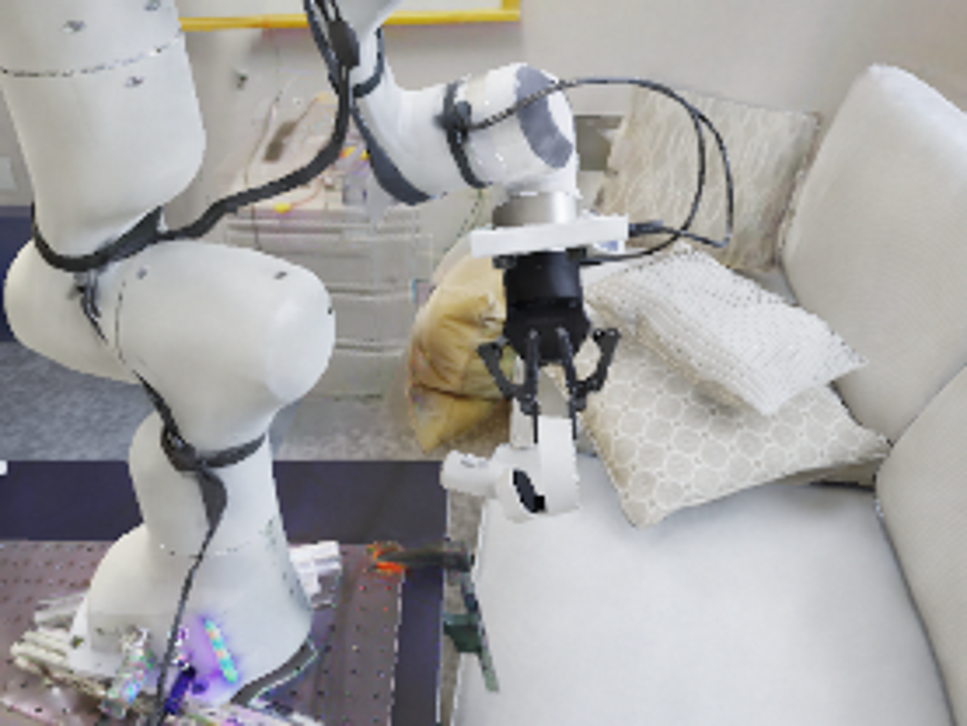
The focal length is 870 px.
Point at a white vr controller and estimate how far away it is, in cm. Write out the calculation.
Location: (560, 500)
Endpoints: (444, 487), (575, 460)
Apparent size = √((575 − 444)² + (487 − 460)²) = 134 px
Real size ≈ 12.5 cm
Distance from the camera = focal length × real size ÷ apparent size = 870 × 12.5 ÷ 134 = 81.2 cm
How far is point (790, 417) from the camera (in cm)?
140.7
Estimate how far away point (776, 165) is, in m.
2.001
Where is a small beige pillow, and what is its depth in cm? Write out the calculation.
Location: (783, 361)
Endpoints: (615, 273), (818, 387)
Apparent size = √((818 − 615)² + (387 − 273)²) = 233 px
Real size ≈ 36.7 cm
Distance from the camera = focal length × real size ÷ apparent size = 870 × 36.7 ÷ 233 = 137.0 cm
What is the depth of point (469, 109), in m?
0.743
